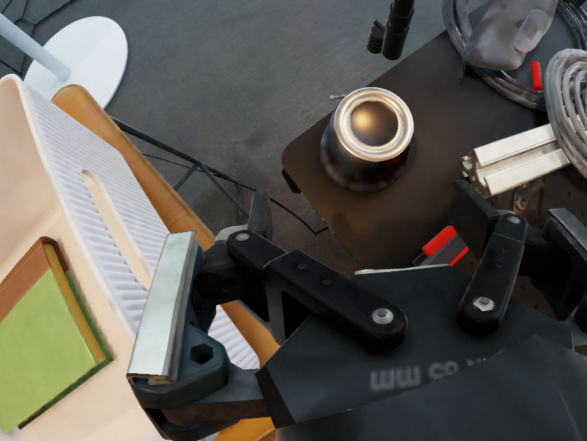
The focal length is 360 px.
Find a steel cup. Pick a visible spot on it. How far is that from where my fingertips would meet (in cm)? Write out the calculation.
Where the fingertips would meet: at (360, 190), depth ~ 17.2 cm
Steel cup: at (381, 124), depth ~ 24.0 cm
Ahead = object depth - fingertip depth = 24.0 - 17.2 = 6.8 cm
Right of the fingertips ~ 2.9 cm
Down from the fingertips ~ -4.9 cm
Straight-line distance = sqrt(ahead**2 + right**2 + down**2) = sqrt(6.8**2 + 2.9**2 + (-4.9)**2) = 8.9 cm
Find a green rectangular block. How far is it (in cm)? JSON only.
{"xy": [42, 301], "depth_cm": 29.2}
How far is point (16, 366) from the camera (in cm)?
28.3
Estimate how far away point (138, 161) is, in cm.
36.3
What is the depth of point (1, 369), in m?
0.286
